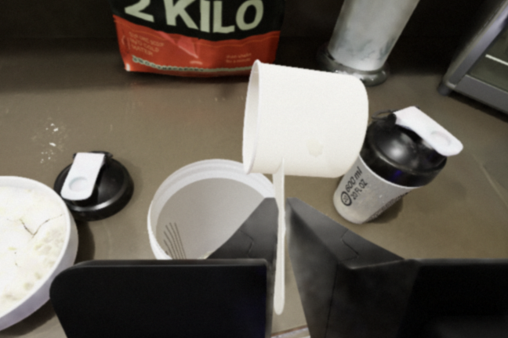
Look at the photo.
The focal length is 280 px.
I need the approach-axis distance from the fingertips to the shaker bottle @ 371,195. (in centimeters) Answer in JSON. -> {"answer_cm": 21.7}
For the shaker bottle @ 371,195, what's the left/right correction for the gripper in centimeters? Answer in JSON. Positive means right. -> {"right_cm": 13.9}
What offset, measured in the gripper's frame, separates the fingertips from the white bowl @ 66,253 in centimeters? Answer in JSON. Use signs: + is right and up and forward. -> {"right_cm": -19.2, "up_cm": -11.9, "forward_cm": 12.5}
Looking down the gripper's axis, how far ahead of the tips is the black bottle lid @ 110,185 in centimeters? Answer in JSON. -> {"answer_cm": 23.6}
